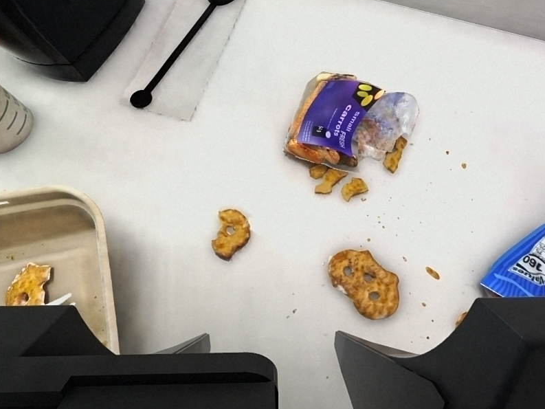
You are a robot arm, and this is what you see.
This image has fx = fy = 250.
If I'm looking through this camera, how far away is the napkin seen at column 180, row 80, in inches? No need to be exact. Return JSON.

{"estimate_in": 10}

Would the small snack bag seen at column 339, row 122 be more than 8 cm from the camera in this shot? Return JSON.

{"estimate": true}

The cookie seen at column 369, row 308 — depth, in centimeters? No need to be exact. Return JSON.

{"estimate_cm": 21}

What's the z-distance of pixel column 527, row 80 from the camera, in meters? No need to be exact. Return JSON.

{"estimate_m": 0.27}

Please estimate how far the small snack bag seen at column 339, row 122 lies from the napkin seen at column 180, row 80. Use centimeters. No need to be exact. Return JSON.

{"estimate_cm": 18}

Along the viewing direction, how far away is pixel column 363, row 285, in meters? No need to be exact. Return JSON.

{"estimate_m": 0.21}

